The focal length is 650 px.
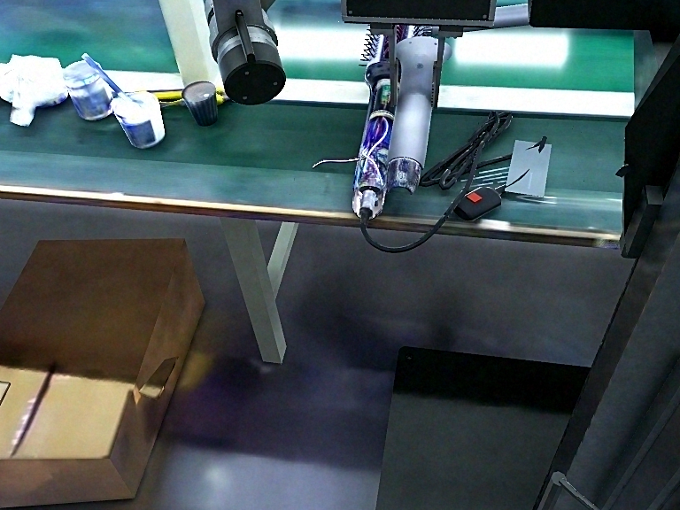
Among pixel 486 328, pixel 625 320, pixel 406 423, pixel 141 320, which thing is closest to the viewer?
pixel 625 320

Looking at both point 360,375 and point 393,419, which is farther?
point 360,375

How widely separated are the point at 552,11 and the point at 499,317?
121.3 centimetres

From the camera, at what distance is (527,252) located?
163.1cm

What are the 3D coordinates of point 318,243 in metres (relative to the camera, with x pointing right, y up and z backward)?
(-0.057, 0.032, -1.706)

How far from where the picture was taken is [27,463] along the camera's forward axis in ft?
3.661

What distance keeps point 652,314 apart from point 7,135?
34.46 inches

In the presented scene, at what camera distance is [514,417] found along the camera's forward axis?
39.17 inches

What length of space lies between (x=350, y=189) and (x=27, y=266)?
0.929 meters

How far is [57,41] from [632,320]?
1.051 meters

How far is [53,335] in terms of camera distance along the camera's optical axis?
1.272m

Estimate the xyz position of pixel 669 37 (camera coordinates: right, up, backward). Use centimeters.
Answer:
(17.7, 11.7, -34.8)

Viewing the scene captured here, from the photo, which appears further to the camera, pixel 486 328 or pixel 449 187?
pixel 486 328

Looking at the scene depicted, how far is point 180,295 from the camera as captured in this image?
1.428 metres

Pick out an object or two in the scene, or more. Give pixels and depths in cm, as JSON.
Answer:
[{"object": "small white container", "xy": [140, 114], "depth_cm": 84.0}, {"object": "grey handle cover shell", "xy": [410, 141], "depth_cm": 71.6}, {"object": "blue-grey stick", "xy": [111, 83], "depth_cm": 84.2}, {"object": "crumpled white wipe", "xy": [32, 77], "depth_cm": 94.7}]

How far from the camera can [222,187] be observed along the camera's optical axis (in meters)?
0.806

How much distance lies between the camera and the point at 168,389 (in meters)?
1.413

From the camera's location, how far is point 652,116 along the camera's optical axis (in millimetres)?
318
